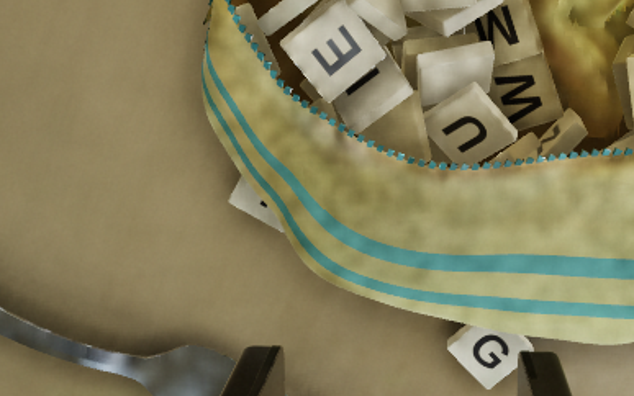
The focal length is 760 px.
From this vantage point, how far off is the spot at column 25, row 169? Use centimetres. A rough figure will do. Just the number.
24

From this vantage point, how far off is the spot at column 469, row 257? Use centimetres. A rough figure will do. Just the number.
18

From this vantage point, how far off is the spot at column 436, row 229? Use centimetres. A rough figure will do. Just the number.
18

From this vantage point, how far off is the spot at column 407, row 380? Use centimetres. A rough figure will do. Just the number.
24

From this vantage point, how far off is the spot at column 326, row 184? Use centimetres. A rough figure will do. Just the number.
18

